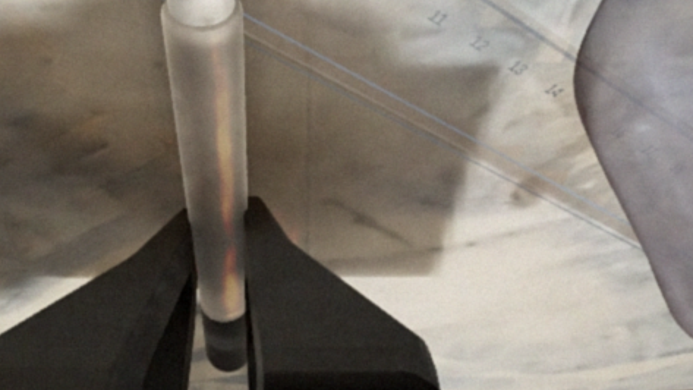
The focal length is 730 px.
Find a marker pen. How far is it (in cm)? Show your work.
Location: (195, 87)
Opposite edges: (171, 97), (244, 95)
Size in the image = √((244 - 171)² + (97 - 95)²) = 73 px
Real size ≈ 1.2 cm
Depth = focal length · real size / size in the image = 730 · 1.2 / 73 = 12.0 cm
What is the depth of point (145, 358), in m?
0.10
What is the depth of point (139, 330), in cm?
9.8
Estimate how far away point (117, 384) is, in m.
0.09
